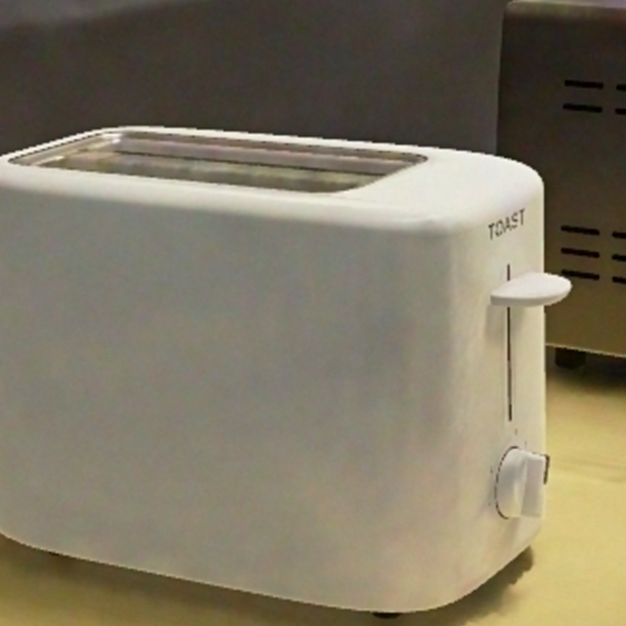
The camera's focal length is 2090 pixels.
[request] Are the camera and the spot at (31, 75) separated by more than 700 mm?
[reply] Yes
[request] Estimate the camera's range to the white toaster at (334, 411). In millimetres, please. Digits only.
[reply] 779
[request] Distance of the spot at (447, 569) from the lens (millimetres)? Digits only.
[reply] 794
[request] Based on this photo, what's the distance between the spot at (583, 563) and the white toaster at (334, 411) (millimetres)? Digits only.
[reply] 150
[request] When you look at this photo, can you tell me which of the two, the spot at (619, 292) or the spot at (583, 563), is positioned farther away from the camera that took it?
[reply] spot at (619, 292)
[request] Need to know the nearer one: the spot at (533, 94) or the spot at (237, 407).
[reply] spot at (237, 407)
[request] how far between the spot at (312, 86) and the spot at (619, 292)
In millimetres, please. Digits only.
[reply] 375
